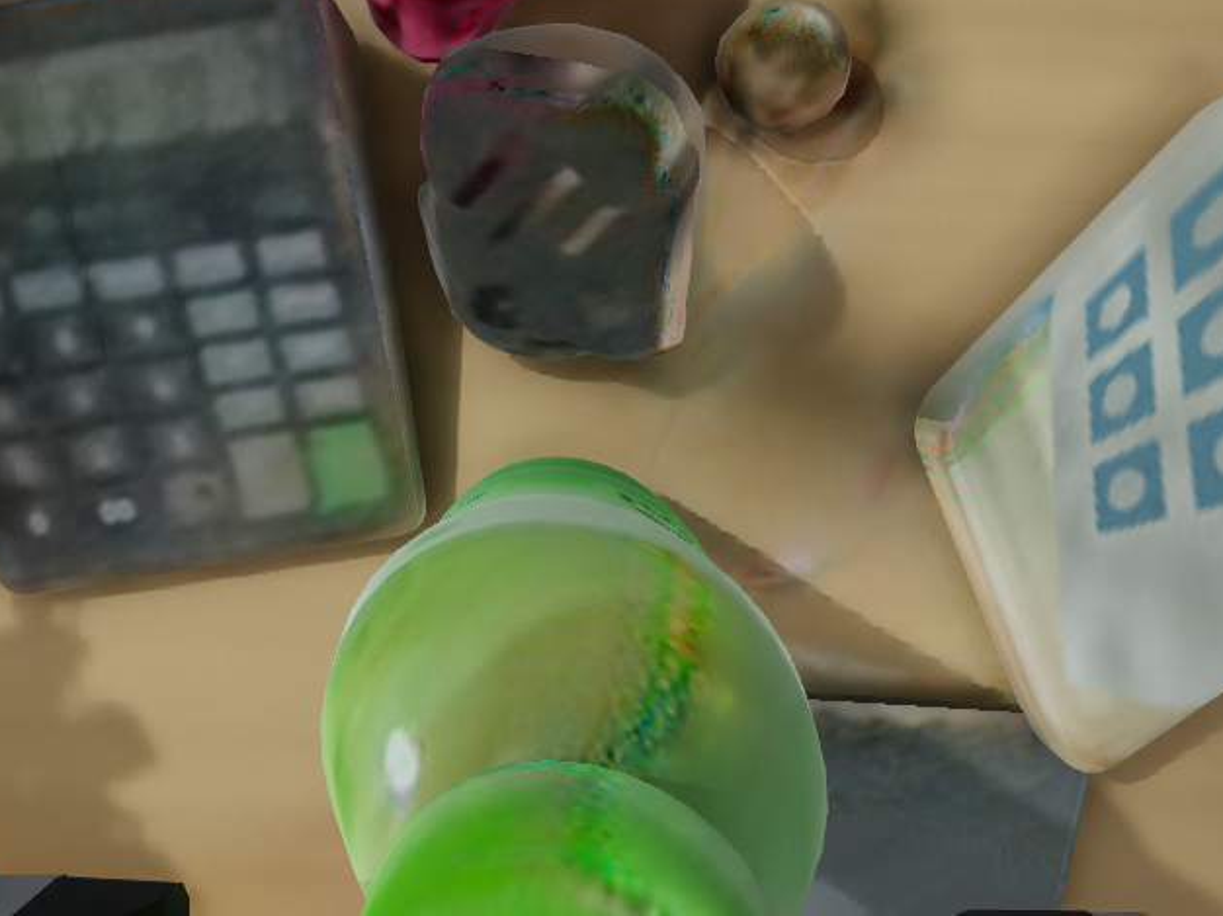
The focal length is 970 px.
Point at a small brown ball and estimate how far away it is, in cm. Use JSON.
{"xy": [807, 51], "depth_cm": 25.5}
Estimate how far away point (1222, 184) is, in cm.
24.3
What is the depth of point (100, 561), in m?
0.27
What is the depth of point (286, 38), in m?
0.24
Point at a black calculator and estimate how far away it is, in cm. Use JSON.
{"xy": [182, 340], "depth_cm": 25.4}
